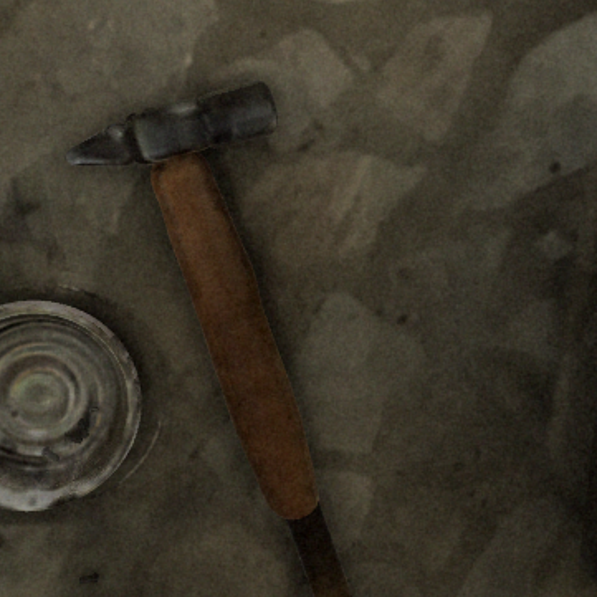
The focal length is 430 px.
Estimate the depth separation of point (487, 576) relative to the hammer located at (260, 420).
4.7 inches
In this picture, how far from the camera is the round shallow dish located at (5, 384)?
10.1 inches
What's the spatial distance between point (513, 533) and point (181, 161)?
13.6 inches
Next: point (181, 161) or point (513, 533), which is closer to the camera?
point (181, 161)
need distance the hammer located at (260, 420) to the round shallow dish located at (5, 384)
6.1 inches
Checking: how far is point (478, 255) from my camera right now?
12.3 inches
I'm trying to figure out if point (434, 503) or point (119, 207) is closer to the camera. Which?
point (119, 207)
